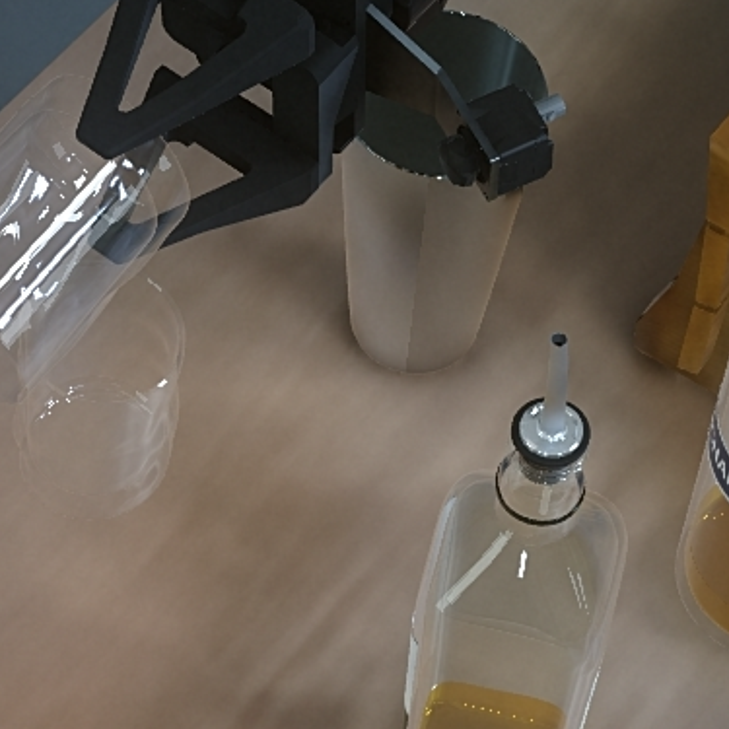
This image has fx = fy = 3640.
Relative to the camera, the clear glass at (x=72, y=220) sits at a depth of 3.8 feet.
The estimated distance from the spot at (x=558, y=257) to the clear glass at (x=72, y=220) is 1.5 feet.
Comparing how far the spot at (x=358, y=22) and the spot at (x=230, y=617) are from the camera, the farther is the spot at (x=230, y=617).
distance from the spot at (x=205, y=6) to the spot at (x=702, y=327) is roughly 1.3 feet
The camera is separated from the spot at (x=558, y=257) by 5.2 feet.
Comparing the spot at (x=572, y=113) with the spot at (x=205, y=6), the nearer to the camera is the spot at (x=205, y=6).
